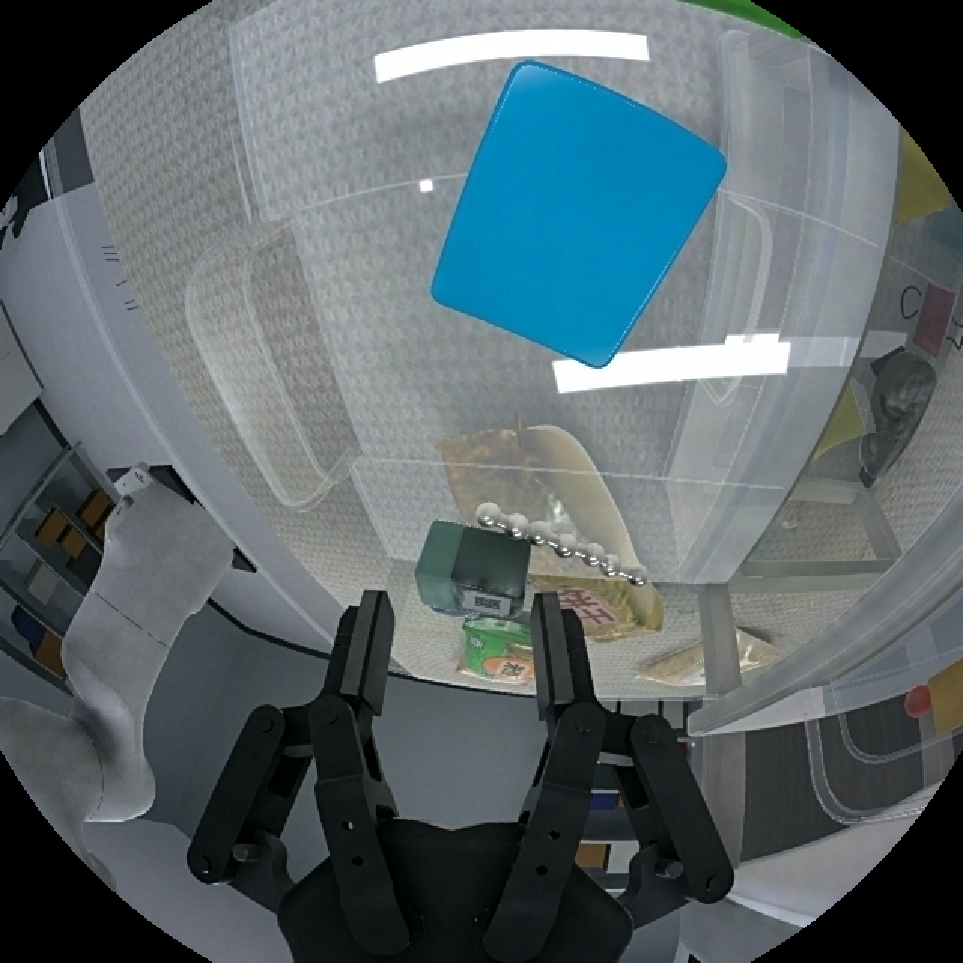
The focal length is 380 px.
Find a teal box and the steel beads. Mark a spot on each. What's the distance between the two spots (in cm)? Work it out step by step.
Teal box: at (456, 581), depth ~ 11.4 cm
Steel beads: at (539, 528), depth ~ 11.7 cm
Difference across the image ~ 3.0 cm
Depth difference = 11.7 - 11.4 = 0.3 cm
Straight-line distance = sqrt(difference across the image**2 + depth difference**2) = sqrt(3.0**2 + 0.3**2) = 3.0 cm
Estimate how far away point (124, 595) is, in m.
0.231
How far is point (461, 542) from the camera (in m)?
0.123
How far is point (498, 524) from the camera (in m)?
0.117
